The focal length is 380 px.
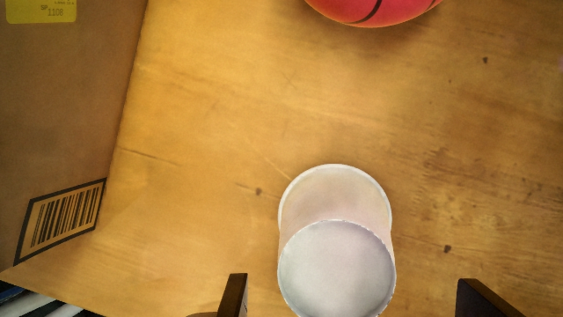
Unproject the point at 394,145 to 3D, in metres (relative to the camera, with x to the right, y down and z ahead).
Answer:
(0.086, -0.010, 0.286)

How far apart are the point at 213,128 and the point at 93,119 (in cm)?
8.6

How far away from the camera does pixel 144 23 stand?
30.0 cm

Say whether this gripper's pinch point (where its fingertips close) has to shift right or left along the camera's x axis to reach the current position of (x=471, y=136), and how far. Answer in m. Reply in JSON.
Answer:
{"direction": "right", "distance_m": 0.112}

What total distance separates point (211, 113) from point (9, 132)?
137mm

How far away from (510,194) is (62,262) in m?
0.374

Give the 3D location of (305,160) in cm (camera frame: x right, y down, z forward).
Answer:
(1.9, 0.2, 29.6)

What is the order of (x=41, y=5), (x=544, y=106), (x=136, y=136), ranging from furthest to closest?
1. (x=136, y=136)
2. (x=544, y=106)
3. (x=41, y=5)

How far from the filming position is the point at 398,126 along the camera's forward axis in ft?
0.932

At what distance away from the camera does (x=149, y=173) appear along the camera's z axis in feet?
1.027

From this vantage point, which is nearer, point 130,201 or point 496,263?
point 496,263

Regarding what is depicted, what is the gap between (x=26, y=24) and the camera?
0.188m

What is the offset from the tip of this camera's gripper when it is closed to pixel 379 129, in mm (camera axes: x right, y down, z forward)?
(46, -76, 123)

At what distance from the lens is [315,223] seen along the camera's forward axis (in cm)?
19.0

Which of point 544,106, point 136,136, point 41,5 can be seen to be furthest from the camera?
point 136,136

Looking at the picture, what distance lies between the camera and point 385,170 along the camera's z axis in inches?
11.38

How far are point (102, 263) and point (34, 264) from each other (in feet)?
0.214

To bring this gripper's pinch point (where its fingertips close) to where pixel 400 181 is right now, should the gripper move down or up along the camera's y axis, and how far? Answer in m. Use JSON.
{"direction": "up", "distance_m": 0.036}

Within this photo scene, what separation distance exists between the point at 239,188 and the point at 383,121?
0.125 meters

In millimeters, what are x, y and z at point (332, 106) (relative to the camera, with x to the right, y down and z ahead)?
(39, -40, 289)

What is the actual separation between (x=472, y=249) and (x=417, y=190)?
62 mm

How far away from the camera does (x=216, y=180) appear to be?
1.006 feet

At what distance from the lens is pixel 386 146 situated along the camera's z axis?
0.287 metres

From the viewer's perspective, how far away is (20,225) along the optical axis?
235mm

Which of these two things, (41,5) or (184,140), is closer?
(41,5)

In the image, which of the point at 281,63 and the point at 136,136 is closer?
the point at 281,63

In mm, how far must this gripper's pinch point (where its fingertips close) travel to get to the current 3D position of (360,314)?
48
